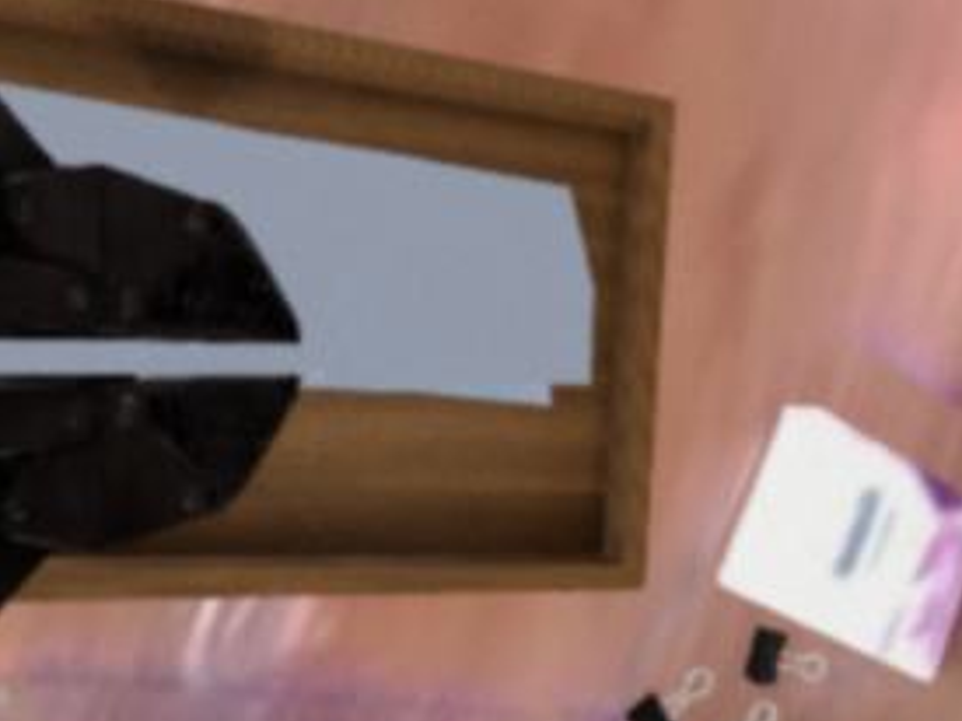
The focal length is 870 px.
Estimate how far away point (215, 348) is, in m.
0.186
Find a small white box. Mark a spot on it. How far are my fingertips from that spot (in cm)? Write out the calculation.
Where the fingertips would meet: pixel (243, 359), depth ≈ 19.6 cm
Small white box: pixel (862, 533), depth ≈ 32.3 cm
Forward = object depth − fingertip depth = 32.3 − 19.6 = 12.7 cm
Right of the fingertips ≈ 18.3 cm
Down from the fingertips ≈ 6.5 cm
Total distance = √(forward² + right² + down²) = √(12.7² + 18.3² + 6.5²) = 23.2 cm
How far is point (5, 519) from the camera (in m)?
0.107
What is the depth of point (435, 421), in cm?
27.5
